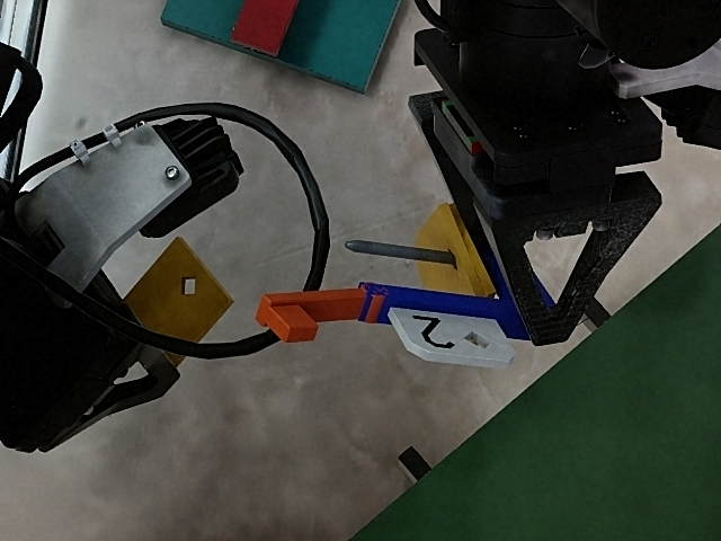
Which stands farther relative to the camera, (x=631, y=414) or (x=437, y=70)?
(x=631, y=414)

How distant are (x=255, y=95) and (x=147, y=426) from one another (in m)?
0.177

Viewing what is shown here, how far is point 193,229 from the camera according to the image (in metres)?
1.143

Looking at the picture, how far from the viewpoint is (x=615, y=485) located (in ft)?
3.324

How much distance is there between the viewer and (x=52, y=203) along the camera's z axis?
3.023ft

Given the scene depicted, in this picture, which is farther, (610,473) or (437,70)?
(610,473)

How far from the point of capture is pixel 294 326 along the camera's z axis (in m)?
0.826

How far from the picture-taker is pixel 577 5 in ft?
2.459

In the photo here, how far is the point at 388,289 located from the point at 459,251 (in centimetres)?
5.6

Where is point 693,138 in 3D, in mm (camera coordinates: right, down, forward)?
(128, -51, 884)

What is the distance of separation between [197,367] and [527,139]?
13.60 inches

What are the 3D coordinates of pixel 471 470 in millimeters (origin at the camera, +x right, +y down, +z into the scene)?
(49, 89, 1016)

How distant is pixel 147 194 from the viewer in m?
0.913

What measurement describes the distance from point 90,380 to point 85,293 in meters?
0.035

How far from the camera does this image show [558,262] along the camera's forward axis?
1133mm

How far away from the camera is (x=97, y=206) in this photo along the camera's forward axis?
914 mm

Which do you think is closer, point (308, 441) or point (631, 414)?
point (631, 414)
